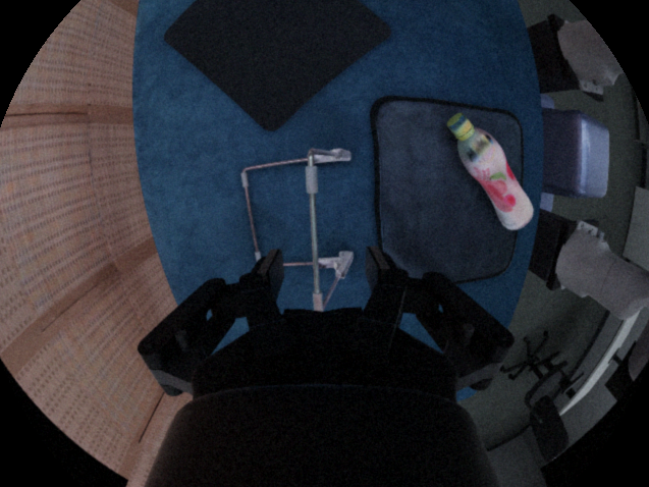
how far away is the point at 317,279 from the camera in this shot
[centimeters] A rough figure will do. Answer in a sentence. Along the camera's viewing axis, the point at 317,279 is 19 centimeters out.
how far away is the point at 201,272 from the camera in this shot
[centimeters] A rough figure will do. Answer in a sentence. Along the camera's viewing axis, the point at 201,272 is 37 centimeters out.
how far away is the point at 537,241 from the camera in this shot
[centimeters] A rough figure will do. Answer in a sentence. Along the camera's viewing axis, the point at 537,241 is 43 centimeters out.
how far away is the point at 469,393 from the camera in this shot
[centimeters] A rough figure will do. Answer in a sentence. Along the camera's viewing axis, the point at 469,393 is 54 centimeters out.
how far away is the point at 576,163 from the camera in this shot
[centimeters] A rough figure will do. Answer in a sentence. Along the camera's viewing axis, the point at 576,163 is 29 centimeters out.
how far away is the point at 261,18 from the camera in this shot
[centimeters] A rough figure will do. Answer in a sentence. Along the camera's viewing axis, the point at 261,18 is 22 centimeters out.
